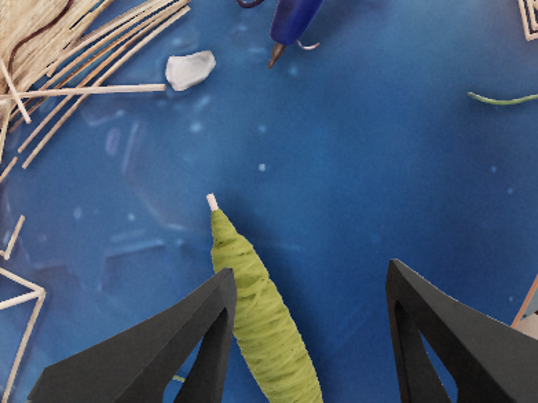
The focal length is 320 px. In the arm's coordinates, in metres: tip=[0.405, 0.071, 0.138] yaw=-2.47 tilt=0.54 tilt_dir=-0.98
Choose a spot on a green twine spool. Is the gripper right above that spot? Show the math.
Green twine spool: pixel (277, 330)
Where the gripper would land: (304, 247)
Gap right in the image ≈ -0.016 m
Gap up in the image ≈ -0.042 m
Image right, in the arm's axes = (cos(yaw), sin(yaw)) = (cos(-2.47), sin(-2.47)) = (-0.783, -0.622)
Image up, in the arm's axes = (-sin(yaw), cos(yaw)) = (0.622, -0.783)
Move = gap right × image right + gap up × image up = -0.016 × (-0.783, -0.622) + (-0.042) × (0.622, -0.783) = (-0.014, 0.043) m
Target = tip + move = (0.405, 0.071) + (-0.014, 0.043) = (0.391, 0.114) m
Distance to move = √((-0.014)² + 0.043²) = 0.045 m
Lined up (within 0.02 m)? 0.045 ≥ 0.02, so no
